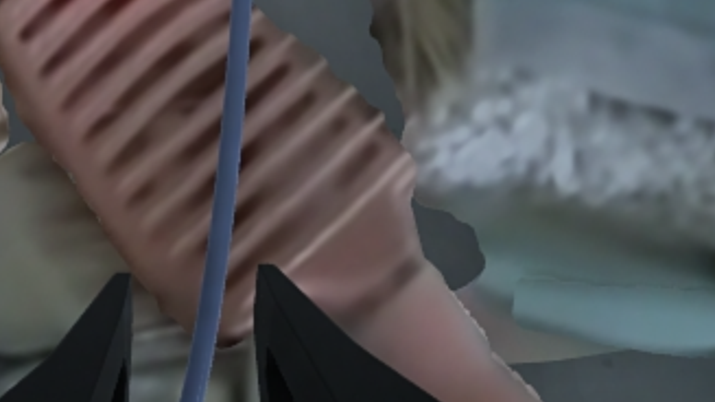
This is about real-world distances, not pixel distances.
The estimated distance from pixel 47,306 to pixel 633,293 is 155mm.
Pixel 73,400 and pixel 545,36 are 161mm apart.
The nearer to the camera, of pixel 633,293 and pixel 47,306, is pixel 47,306.
